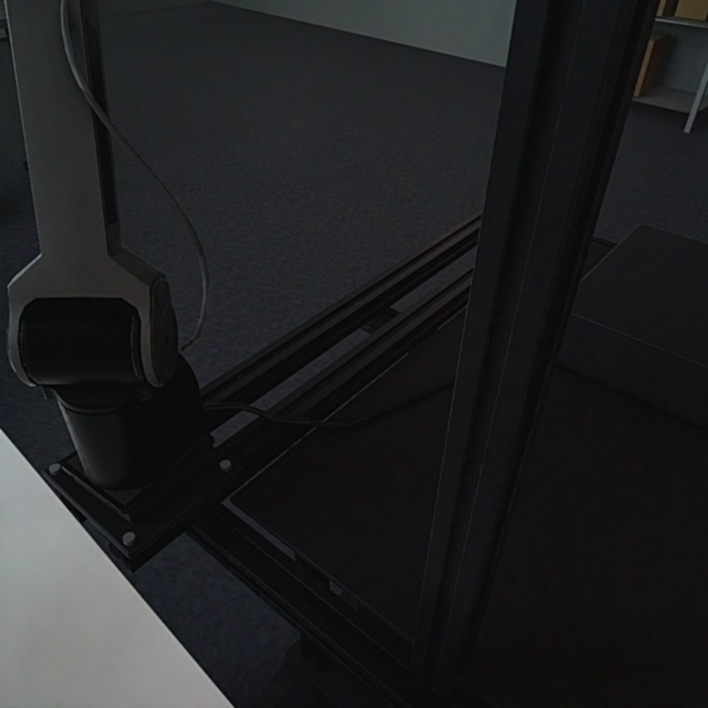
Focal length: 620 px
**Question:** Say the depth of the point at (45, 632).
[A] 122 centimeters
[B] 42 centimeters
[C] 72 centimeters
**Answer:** [B] 42 centimeters

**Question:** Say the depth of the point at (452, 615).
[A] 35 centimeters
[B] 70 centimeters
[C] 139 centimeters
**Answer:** [A] 35 centimeters

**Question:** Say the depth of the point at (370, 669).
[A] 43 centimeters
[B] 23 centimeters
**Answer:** [A] 43 centimeters

